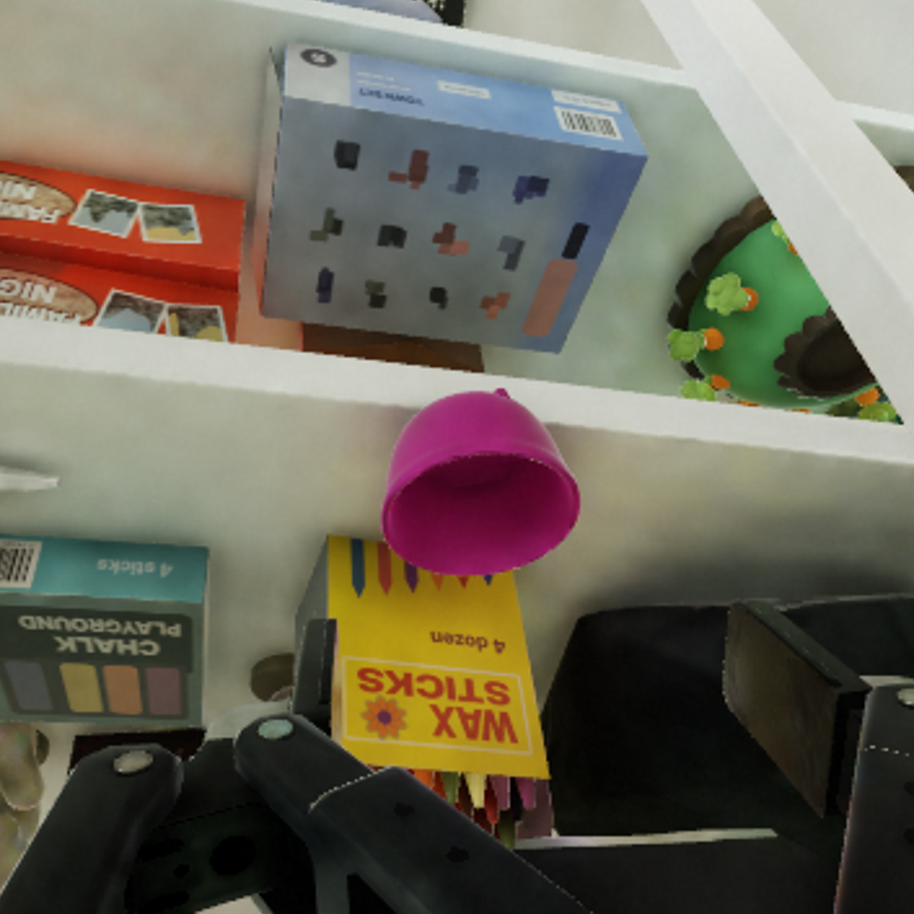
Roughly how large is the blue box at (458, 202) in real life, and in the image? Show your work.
True size ≈ 19.7 cm
Opposite edges: (258, 177), (618, 222)
Apparent size = √((618 − 258)² + (222 − 177)²) = 363 px
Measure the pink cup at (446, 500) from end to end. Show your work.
True size ≈ 5.6 cm
Opposite edges: (383, 532), (556, 445)
Apparent size = √((556 − 383)² + (532 − 445)²) = 194 px
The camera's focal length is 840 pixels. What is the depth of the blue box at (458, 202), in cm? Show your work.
Distance from the camera = focal length × true size / apparent size = 840 × 19.7 / 363 = 45.6 cm
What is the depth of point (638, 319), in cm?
59.4
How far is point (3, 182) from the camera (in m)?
0.47
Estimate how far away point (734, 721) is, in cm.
26.9
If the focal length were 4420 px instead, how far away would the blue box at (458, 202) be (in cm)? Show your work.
Distance from the camera = focal length × true size / apparent size = 4420 × 19.7 / 363 = 239.9 cm
